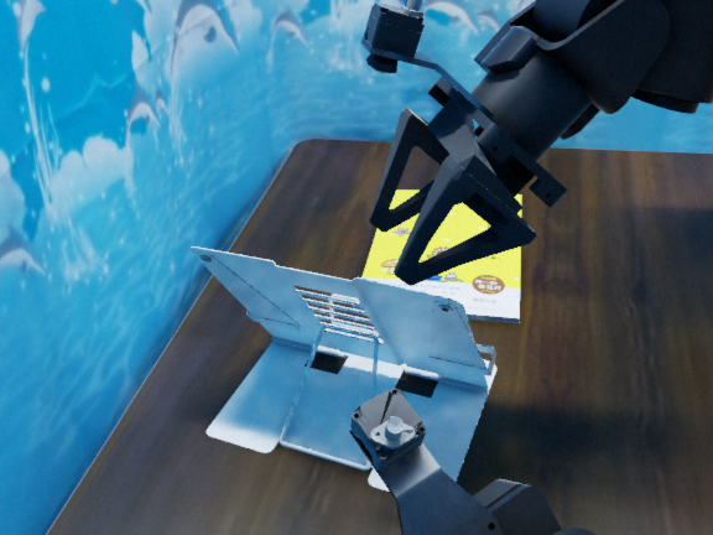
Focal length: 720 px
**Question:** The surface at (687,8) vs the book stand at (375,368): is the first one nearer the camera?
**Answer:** Yes.

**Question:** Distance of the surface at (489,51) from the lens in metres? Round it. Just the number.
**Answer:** 0.43

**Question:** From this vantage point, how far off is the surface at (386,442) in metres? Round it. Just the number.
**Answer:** 0.31

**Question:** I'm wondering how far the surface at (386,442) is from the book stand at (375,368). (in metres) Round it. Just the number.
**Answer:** 0.25

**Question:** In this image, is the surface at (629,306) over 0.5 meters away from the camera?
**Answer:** Yes.

